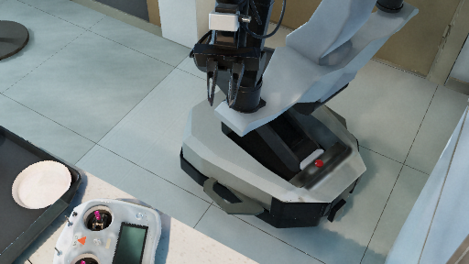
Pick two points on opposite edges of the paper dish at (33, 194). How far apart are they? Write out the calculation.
Actual size ≈ 10.4 cm
Opposite edges: (19, 205), (61, 163)
Apparent size = √((61 − 19)² + (205 − 163)²) = 59 px
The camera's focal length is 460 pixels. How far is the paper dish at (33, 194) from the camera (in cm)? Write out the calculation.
Distance from the camera = focal length × actual size ÷ apparent size = 460 × 10.4 ÷ 59 = 81.1 cm
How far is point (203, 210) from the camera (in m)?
1.824
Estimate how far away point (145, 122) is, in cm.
212.7
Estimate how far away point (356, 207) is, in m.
1.846
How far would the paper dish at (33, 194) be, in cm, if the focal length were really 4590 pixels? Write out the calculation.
Distance from the camera = focal length × actual size ÷ apparent size = 4590 × 10.4 ÷ 59 = 809.1 cm
